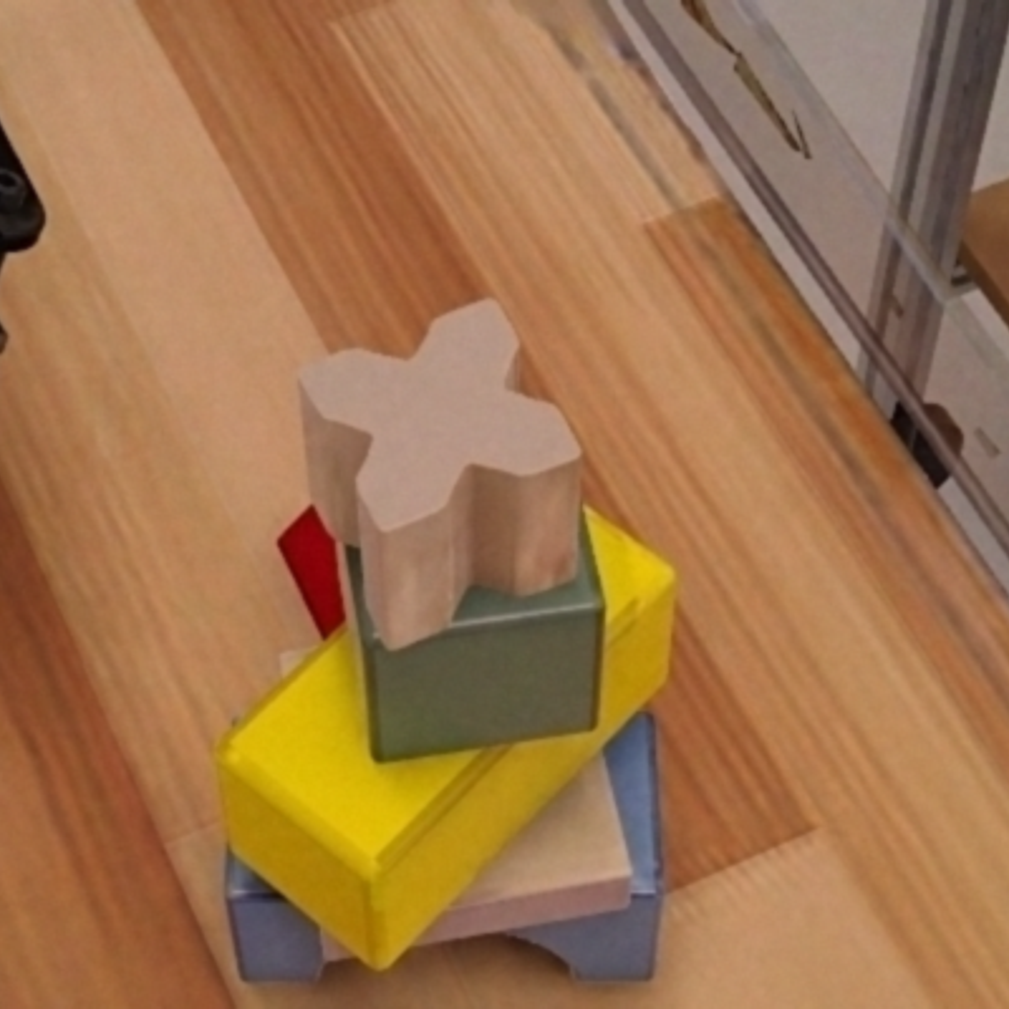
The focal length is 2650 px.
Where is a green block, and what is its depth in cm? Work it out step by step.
Pixel: (538, 664)
Edges: (353, 656), (605, 613)
Size in pixels = sqrt((605 - 353)^2 + (656 - 613)^2) = 256 px
Actual size ≈ 3.0 cm
Depth = focal length * actual size / size in pixels = 2650 * 3.0 / 256 = 31.1 cm
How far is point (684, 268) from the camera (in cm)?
46.1
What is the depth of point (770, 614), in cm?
42.1
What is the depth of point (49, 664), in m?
0.419
